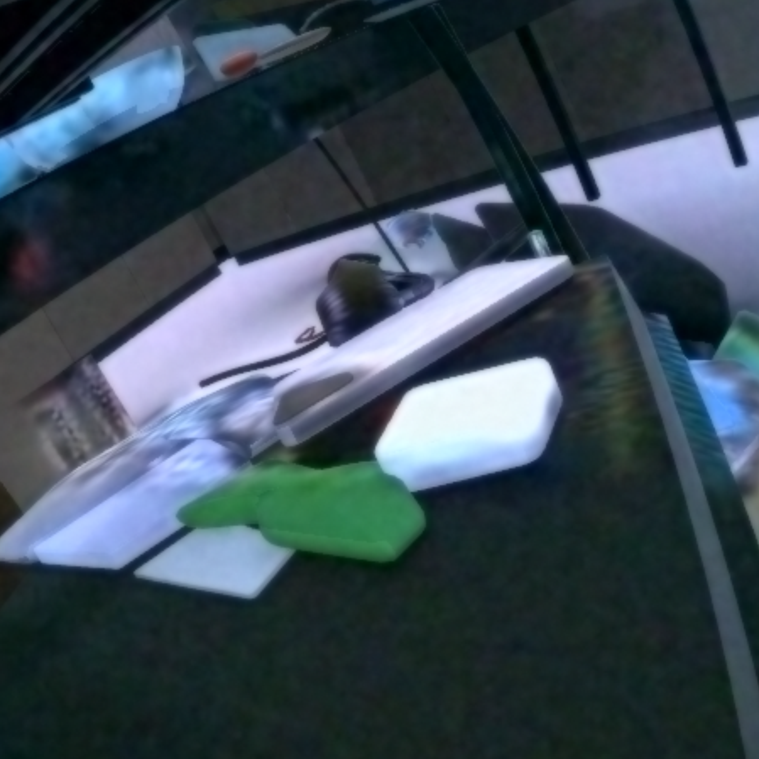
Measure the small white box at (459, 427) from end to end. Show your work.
Real size ≈ 5.5 cm
Edges: (375, 448), (560, 403)
Size in the image = sqrt((560 - 375)^2 + (448 - 403)^2) = 190 px
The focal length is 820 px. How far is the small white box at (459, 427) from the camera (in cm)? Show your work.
Distance from the camera = focal length * real size / size in the image = 820 * 5.5 / 190 = 23.7 cm
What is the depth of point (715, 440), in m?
0.240
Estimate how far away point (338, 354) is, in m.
0.338
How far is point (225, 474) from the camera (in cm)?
29.2
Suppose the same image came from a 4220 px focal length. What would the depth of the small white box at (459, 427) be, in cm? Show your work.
Distance from the camera = focal length * real size / size in the image = 4220 * 5.5 / 190 = 122.2 cm
